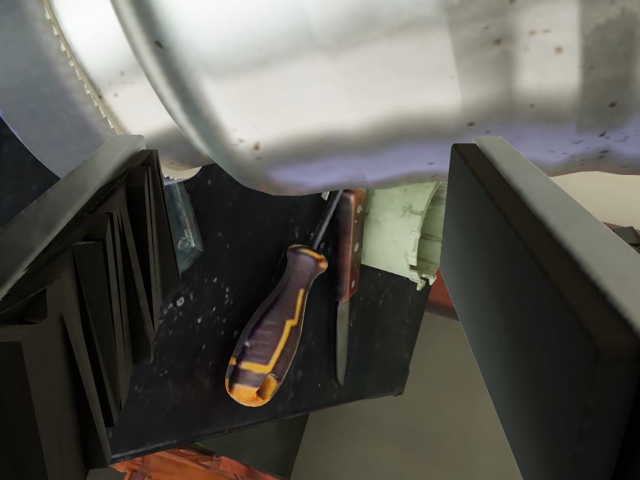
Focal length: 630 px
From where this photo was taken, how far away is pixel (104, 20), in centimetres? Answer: 14.6 centimetres
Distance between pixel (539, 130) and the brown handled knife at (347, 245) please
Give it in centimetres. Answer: 37.7 centimetres
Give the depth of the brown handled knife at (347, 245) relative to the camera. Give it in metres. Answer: 0.518 metres
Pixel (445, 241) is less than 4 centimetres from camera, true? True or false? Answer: False
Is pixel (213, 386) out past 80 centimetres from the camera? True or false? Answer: False
